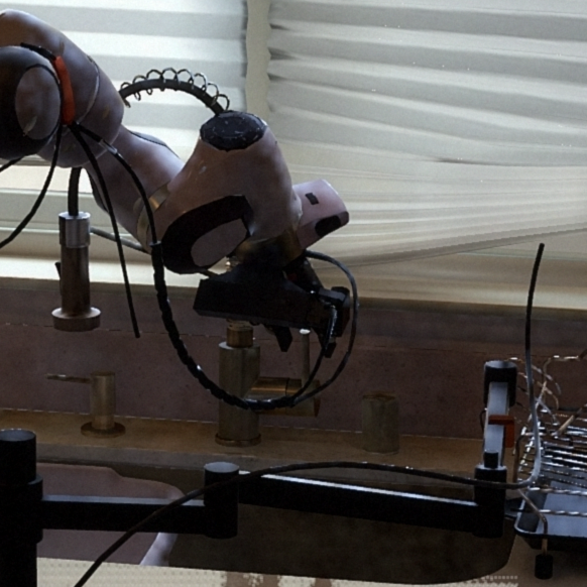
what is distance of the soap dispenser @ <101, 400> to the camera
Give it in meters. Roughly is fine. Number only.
3.4
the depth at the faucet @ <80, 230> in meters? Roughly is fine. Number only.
3.2
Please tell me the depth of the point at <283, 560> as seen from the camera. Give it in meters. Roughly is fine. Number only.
3.4
